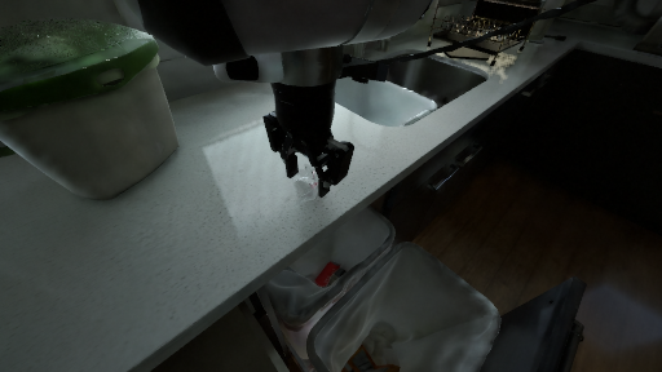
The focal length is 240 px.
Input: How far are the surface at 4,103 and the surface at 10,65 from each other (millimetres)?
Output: Roughly 54 mm.
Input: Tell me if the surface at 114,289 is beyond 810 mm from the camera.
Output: No.
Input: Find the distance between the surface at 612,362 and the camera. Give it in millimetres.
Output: Roughly 1084 mm.
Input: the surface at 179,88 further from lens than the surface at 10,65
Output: Yes.
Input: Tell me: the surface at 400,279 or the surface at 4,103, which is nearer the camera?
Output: The surface at 4,103.
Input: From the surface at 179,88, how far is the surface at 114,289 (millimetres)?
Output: Roughly 581 mm.
